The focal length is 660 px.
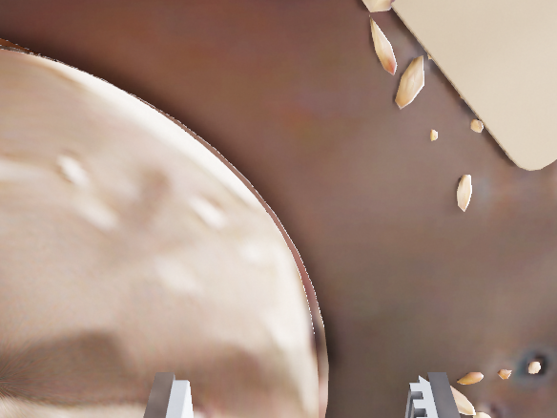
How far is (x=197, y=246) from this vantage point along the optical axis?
138 millimetres

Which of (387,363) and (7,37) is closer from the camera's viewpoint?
(7,37)

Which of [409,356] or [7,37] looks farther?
[409,356]

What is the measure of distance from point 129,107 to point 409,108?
0.056 metres

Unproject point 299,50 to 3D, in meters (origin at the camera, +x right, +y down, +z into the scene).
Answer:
(0.004, -0.032, 0.131)

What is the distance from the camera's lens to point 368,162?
13.8cm

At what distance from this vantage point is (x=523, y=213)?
0.463ft

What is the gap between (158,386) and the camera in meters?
0.125

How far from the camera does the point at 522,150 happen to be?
0.440ft

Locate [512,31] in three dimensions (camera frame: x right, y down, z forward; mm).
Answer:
(46, -35, 127)

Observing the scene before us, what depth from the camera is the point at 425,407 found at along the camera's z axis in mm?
120

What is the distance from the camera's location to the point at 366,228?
14.3cm

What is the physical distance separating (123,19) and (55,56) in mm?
16

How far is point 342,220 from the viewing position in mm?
142

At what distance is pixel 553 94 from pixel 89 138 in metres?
0.093

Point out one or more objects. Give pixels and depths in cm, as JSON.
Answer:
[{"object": "flat beige stick", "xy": [484, 33], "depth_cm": 12.7}]

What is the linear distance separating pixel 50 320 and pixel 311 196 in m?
0.063

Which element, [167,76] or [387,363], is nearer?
[167,76]
